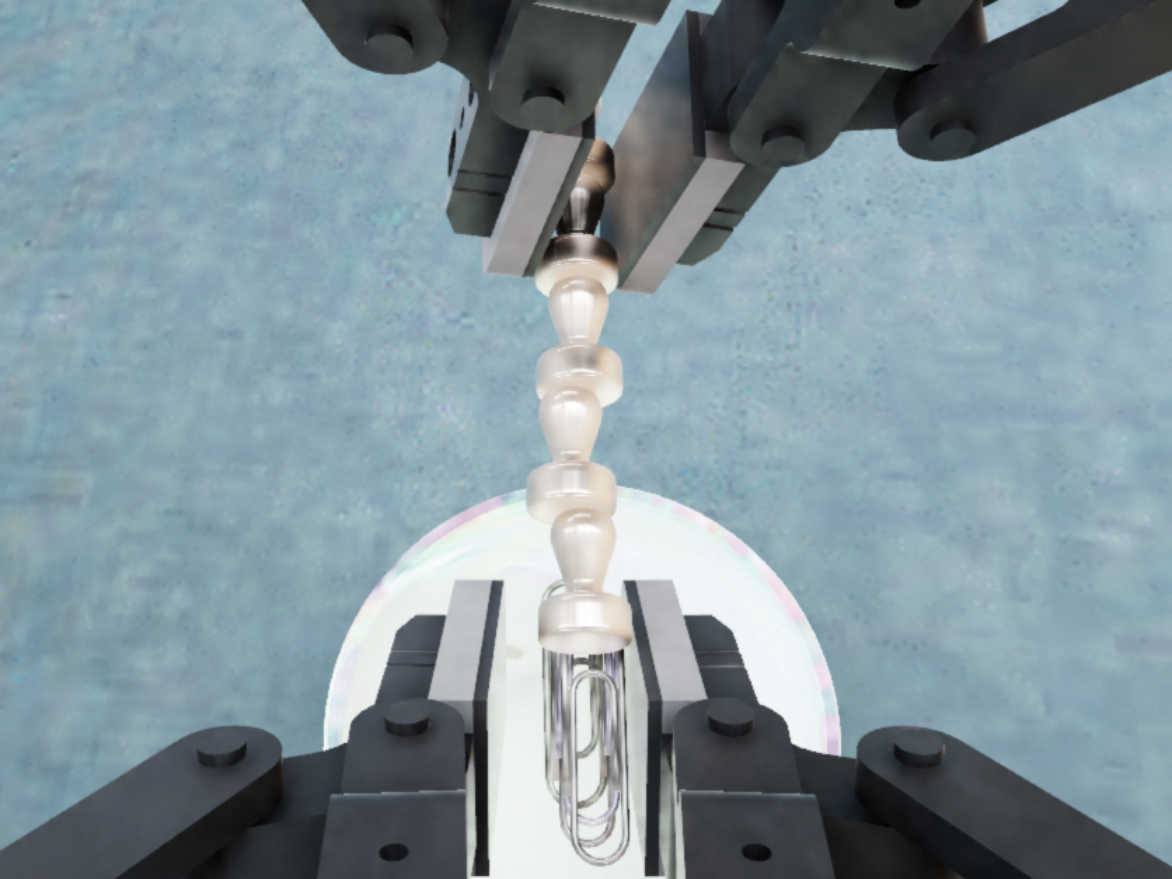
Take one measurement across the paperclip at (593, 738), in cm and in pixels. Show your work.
True size ≈ 2.3 cm
Opposite edges: (591, 668), (598, 866)
Size in pixels = √((598 − 591)² + (866 − 668)²) = 198 px
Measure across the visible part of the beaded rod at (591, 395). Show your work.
True size ≈ 1.1 cm
Opposite edges: (539, 397), (621, 394)
Size in pixels = √((621 − 539)² + (397 − 394)²) = 82 px
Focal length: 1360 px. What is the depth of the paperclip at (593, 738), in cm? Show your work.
Distance from the camera = focal length × true size ÷ size in pixels = 1360 × 2.3 ÷ 198 = 15.8 cm
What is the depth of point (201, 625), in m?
0.300
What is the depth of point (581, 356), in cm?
17.4
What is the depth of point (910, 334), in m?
0.332
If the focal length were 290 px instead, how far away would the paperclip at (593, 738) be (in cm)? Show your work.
Distance from the camera = focal length × true size ÷ size in pixels = 290 × 2.3 ÷ 198 = 3.4 cm
